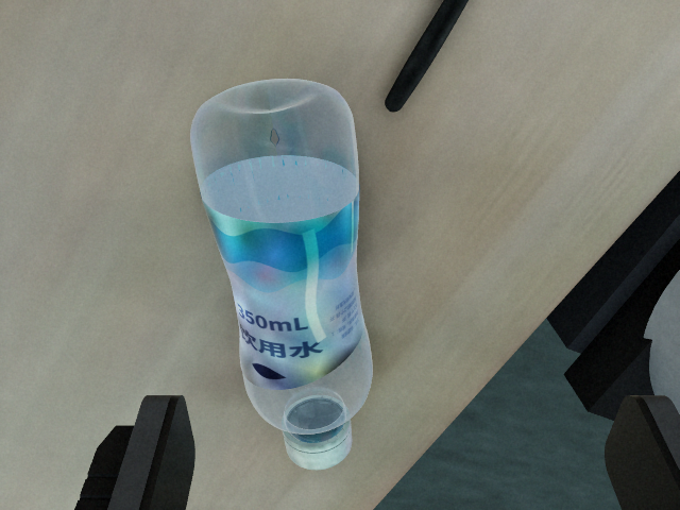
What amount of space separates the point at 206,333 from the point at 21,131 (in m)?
0.12

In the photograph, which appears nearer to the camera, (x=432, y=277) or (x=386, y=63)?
(x=386, y=63)

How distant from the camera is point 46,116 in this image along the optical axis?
9.16 inches

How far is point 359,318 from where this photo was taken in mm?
252

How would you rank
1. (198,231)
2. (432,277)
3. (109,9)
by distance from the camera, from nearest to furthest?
(109,9)
(198,231)
(432,277)

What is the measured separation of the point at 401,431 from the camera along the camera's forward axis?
0.34 meters

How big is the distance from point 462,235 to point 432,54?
8.4 centimetres

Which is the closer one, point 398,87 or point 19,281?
point 398,87

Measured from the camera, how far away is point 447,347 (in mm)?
316

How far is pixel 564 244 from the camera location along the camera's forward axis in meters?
0.29

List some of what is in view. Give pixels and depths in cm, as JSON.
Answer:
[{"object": "clear bottle", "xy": [296, 217], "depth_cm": 20.4}, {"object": "black spoon", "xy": [446, 21], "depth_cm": 22.9}]

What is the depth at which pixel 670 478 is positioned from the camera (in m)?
0.11

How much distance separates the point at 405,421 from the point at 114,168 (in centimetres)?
19.7

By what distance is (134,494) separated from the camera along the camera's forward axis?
0.336 ft

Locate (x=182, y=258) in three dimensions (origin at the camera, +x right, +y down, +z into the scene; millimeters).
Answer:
(-67, 2, 271)

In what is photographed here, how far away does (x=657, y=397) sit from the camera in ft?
0.39

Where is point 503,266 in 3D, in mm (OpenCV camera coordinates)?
(76, 5, 295)

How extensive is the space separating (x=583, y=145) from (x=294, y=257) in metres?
0.14
